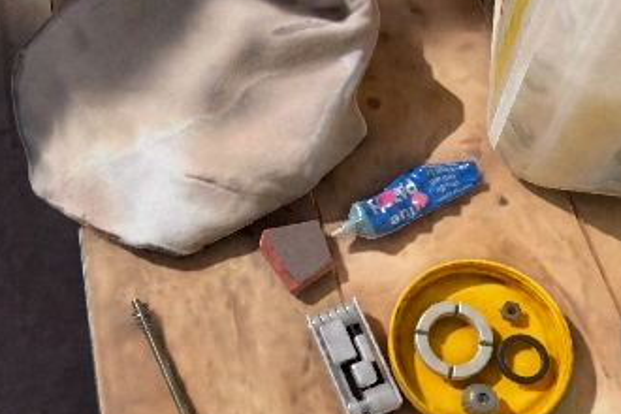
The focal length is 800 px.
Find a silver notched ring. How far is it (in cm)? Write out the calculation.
Position in the image: (435, 313)
Edges: (427, 366), (479, 314)
Span in the image = √((479 − 427)² + (366 − 314)²) = 74 px
Actual span ≈ 4.0 cm
Distance = focal length × actual span / span in the image = 800 × 4.0 / 74 = 43.2 cm
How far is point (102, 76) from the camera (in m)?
0.53
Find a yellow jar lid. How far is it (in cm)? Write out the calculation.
Position in the image: (437, 396)
Edges: (387, 348), (571, 348)
Span in the image = 571 − 387 = 184 px
Actual span ≈ 9.4 cm
Distance = focal length × actual span / span in the image = 800 × 9.4 / 184 = 40.9 cm
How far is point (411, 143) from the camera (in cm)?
49.1
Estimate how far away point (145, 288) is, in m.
0.47
